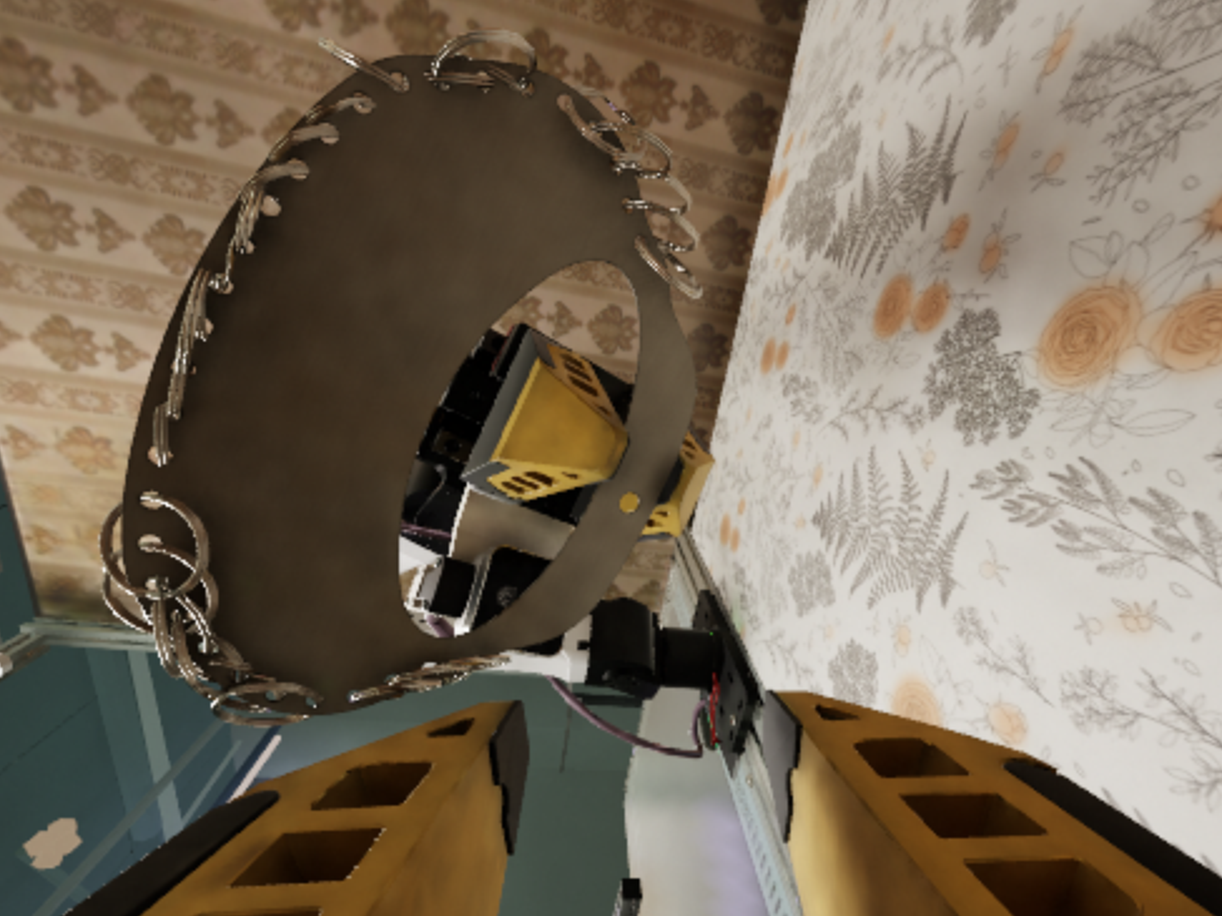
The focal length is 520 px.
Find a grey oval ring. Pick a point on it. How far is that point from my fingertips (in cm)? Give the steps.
Where the fingertips would meet: at (649, 721), depth ≈ 9.2 cm
Grey oval ring: at (302, 485), depth ≈ 12.2 cm
Forward = object depth - fingertip depth = 12.2 - 9.2 = 3.0 cm
Right of the fingertips ≈ -8.2 cm
Down from the fingertips ≈ -4.2 cm
Total distance = √(forward² + right² + down²) = √(3.0² + (-8.2)² + (-4.2)²) = 9.7 cm
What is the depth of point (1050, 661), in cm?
20.5
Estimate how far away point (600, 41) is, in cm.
61.8
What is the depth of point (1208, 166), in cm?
17.3
